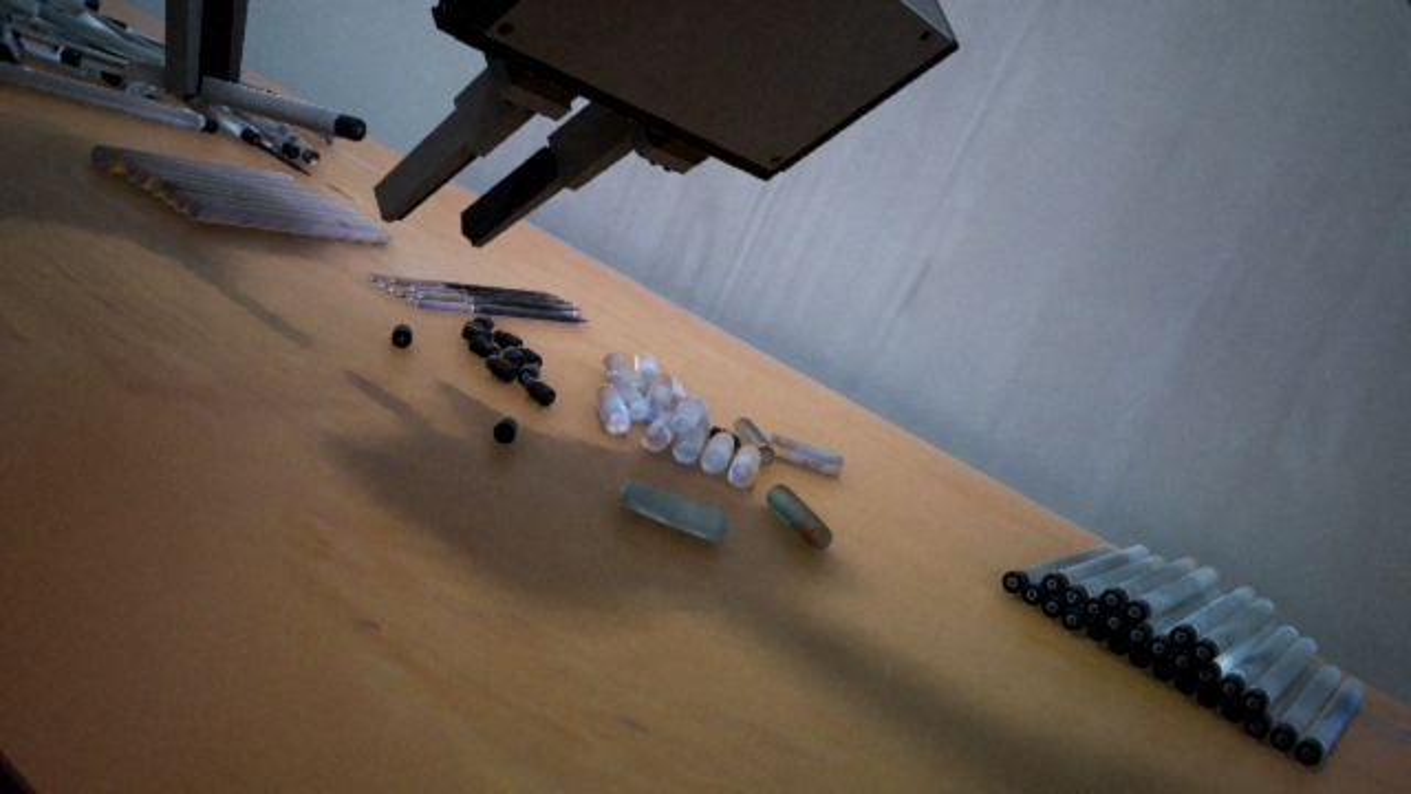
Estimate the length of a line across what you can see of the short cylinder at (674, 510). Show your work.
True size ≈ 3.8 cm
Opposite edges: (622, 490), (727, 530)
Apparent size = √((727 − 622)² + (530 − 490)²) = 112 px
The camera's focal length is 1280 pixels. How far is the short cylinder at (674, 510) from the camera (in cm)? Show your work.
Depth = focal length × true size ÷ apparent size = 1280 × 3.8 ÷ 112 = 43.4 cm
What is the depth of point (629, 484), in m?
0.434
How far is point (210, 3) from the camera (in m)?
0.491
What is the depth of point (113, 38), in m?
0.745
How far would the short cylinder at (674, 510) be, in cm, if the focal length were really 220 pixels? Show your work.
Depth = focal length × true size ÷ apparent size = 220 × 3.8 ÷ 112 = 7.5 cm
